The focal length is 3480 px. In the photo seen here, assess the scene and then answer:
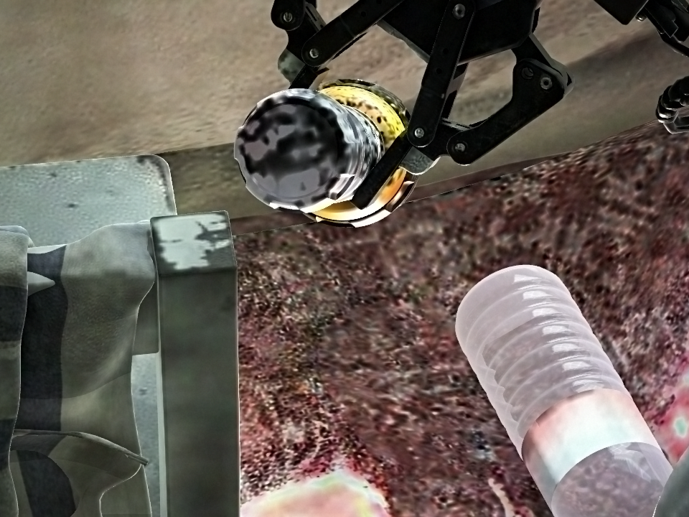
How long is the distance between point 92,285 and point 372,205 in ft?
1.08

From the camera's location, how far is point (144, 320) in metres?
1.29

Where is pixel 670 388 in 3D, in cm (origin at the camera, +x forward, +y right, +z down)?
(174.0, 16.3, 6.5)

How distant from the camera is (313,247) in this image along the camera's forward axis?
1.83 metres

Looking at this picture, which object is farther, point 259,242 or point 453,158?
point 259,242

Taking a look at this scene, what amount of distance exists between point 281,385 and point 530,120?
1.074 ft

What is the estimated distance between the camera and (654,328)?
1.76 m

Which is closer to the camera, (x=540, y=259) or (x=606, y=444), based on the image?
(x=606, y=444)

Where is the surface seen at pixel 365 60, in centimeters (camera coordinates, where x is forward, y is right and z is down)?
(181.8, 1.1, -10.3)

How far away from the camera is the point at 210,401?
4.332 feet

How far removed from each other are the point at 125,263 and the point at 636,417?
1.649 ft

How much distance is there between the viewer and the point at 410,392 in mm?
1778

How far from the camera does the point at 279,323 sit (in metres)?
1.79

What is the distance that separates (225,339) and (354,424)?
0.46 m

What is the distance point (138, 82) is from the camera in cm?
178.6

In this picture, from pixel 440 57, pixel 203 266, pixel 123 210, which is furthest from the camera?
pixel 123 210

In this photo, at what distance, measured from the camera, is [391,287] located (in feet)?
6.00
